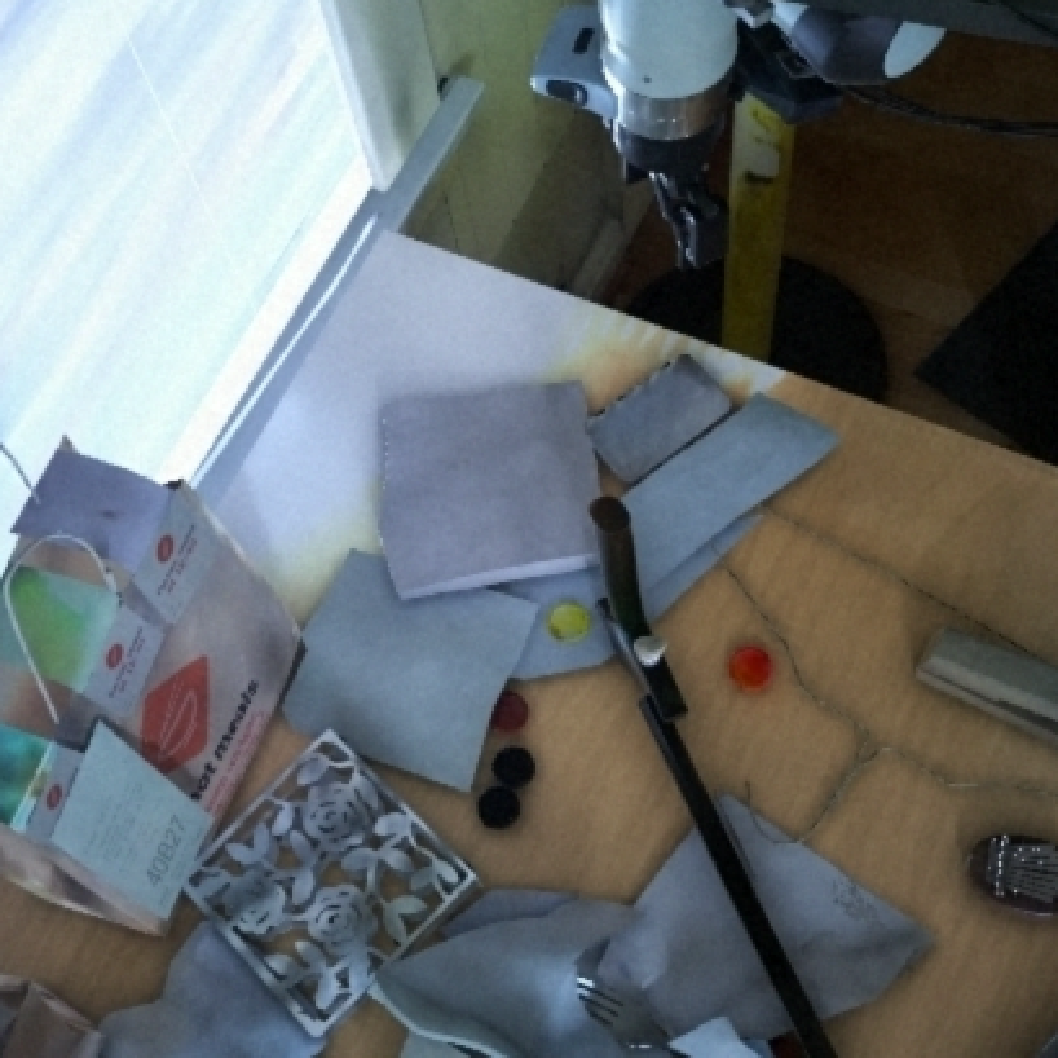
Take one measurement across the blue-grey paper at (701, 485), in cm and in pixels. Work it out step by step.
Real span ≈ 8.0 cm
Endpoints: (675, 458), (745, 532)
Apparent span = sqrt((745 - 675)^2 + (532 - 458)^2) = 102 px
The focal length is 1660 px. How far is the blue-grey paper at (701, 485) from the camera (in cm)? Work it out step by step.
Distance = focal length * real span / apparent span = 1660 * 8.0 / 102 = 130.2 cm
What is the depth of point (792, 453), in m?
1.285
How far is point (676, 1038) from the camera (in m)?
1.113
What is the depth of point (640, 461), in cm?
130.6
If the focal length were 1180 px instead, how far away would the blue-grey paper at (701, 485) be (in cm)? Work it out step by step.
Distance = focal length * real span / apparent span = 1180 * 8.0 / 102 = 92.5 cm
